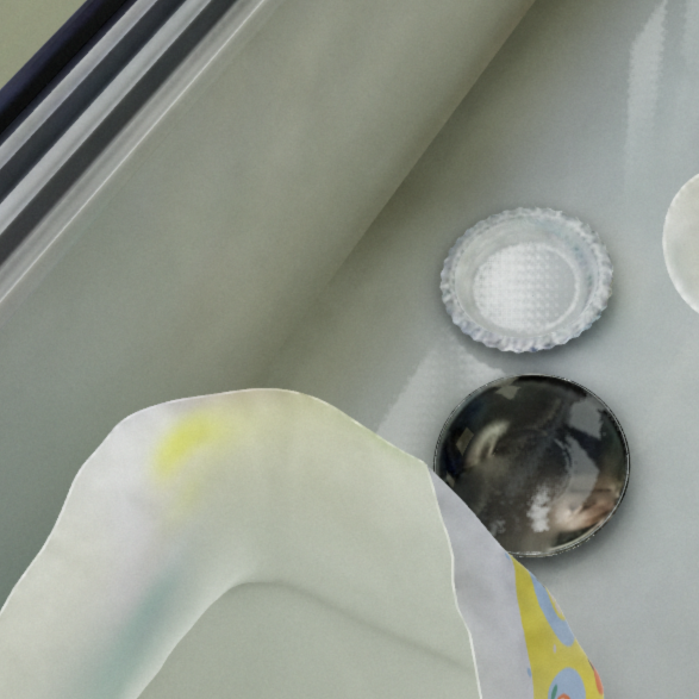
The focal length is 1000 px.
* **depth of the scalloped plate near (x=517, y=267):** 35.4 in
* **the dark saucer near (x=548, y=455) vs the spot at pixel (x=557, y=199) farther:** the spot at pixel (x=557, y=199)
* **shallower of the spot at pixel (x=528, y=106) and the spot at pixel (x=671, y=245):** the spot at pixel (x=671, y=245)
